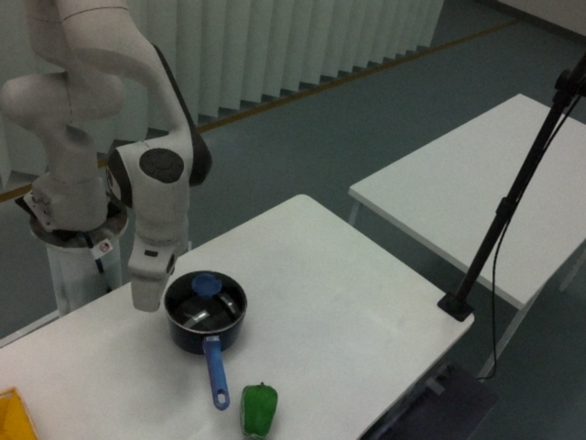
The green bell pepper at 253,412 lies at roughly 3.4 ft from the camera.
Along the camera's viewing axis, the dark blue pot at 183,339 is 3.8 ft out.
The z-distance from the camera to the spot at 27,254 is 7.6 ft.
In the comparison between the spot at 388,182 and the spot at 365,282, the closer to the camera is the spot at 365,282.
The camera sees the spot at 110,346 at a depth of 3.8 ft.
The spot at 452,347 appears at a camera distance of 7.5 ft.
